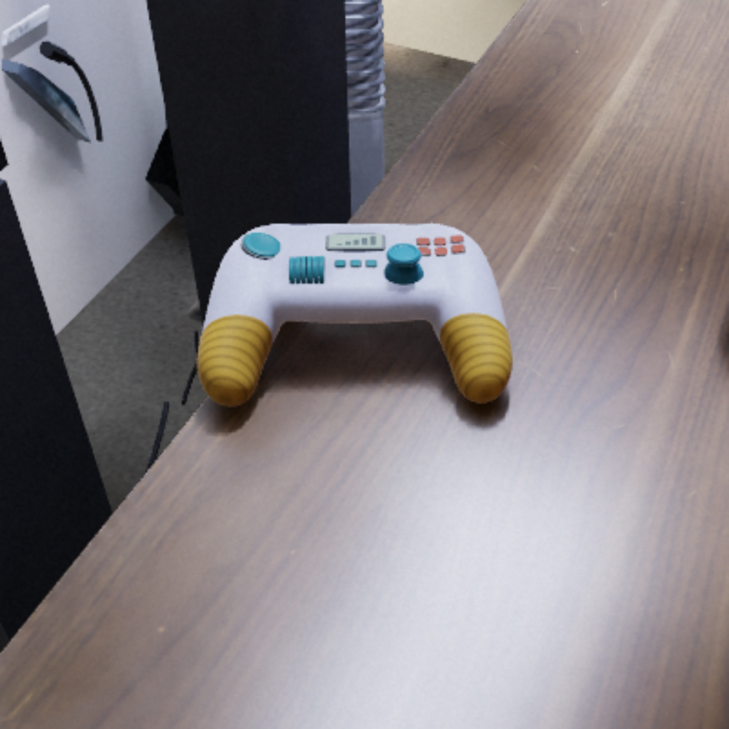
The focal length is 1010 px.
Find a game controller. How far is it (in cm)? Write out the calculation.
Location: (293, 280)
Edge pixels: (205, 316), (503, 311)
Span in pixels = sqrt((503 - 205)**2 + (316 - 311)**2) = 298 px
Real span ~ 15.0 cm
Distance from the camera = focal length * real span / span in pixels = 1010 * 15.0 / 298 = 50.8 cm
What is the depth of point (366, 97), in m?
1.645
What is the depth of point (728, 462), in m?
0.506
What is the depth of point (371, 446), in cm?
50.3
